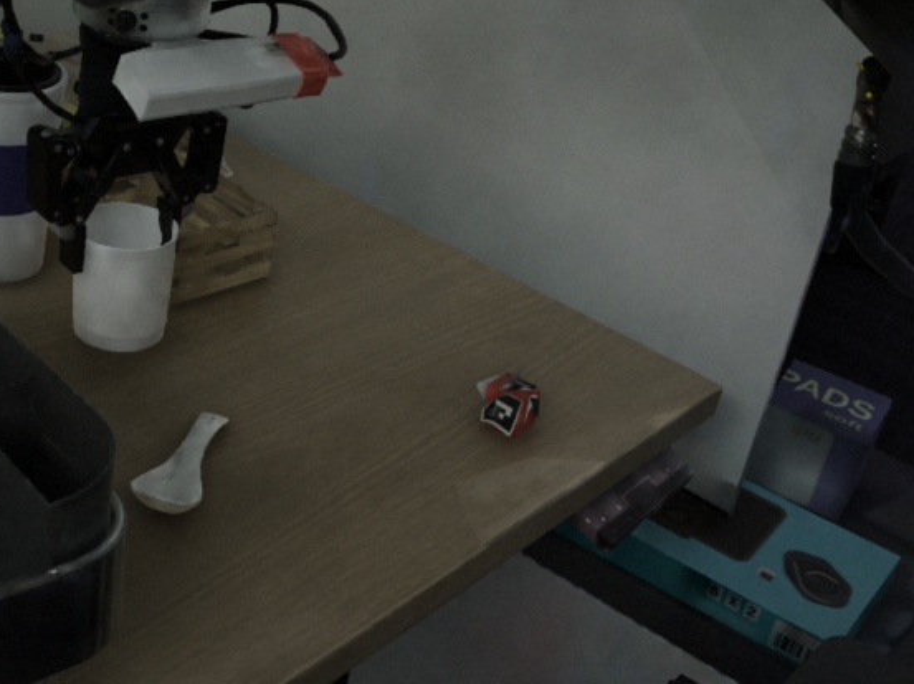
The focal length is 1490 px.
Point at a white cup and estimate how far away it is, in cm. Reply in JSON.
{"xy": [108, 283], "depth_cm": 100.7}
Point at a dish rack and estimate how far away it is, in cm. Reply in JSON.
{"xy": [10, 630], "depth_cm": 67.8}
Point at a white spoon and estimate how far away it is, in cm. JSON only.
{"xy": [167, 483], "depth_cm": 94.7}
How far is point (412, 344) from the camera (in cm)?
115.2
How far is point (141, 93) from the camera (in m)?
0.86
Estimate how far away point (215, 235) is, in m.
1.14
